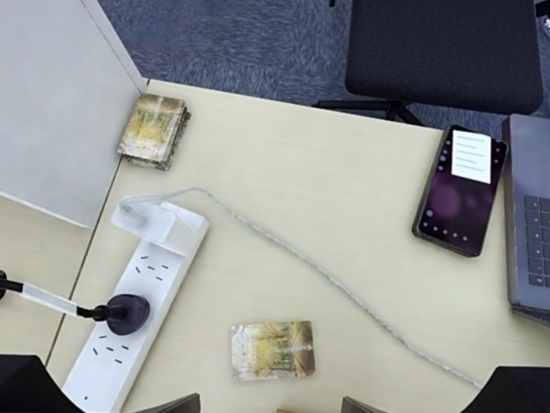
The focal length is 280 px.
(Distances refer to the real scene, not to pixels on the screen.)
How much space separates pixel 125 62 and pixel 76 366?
32.3 centimetres

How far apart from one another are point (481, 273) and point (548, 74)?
1.604 metres

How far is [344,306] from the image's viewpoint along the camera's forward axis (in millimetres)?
294

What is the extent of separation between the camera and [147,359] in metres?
0.275

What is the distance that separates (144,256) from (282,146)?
0.204m

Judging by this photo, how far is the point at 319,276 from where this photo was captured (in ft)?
0.999

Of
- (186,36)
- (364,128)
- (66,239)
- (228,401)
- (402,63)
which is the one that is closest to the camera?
(228,401)

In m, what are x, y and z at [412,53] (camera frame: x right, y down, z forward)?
(0.359, -0.390, 0.765)

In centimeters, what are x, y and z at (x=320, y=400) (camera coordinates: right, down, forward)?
(4.6, 19.8, 26.2)

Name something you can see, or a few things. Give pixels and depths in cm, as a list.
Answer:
- black plug (127, 320): 24.4 cm
- black phone (464, 154): 34.2 cm
- white charger (147, 217): 22.9 cm
- card (249, 350): 27.6 cm
- light grey cable (439, 364): 27.0 cm

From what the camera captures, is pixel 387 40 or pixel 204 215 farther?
pixel 387 40

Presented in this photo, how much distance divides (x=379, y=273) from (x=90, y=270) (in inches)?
12.67

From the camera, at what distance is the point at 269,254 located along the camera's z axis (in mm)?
313

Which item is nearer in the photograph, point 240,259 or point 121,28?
point 240,259

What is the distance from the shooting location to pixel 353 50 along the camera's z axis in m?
0.780

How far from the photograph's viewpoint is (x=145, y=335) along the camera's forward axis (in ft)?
0.850

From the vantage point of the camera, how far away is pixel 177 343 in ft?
0.921

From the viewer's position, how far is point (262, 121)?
0.372m
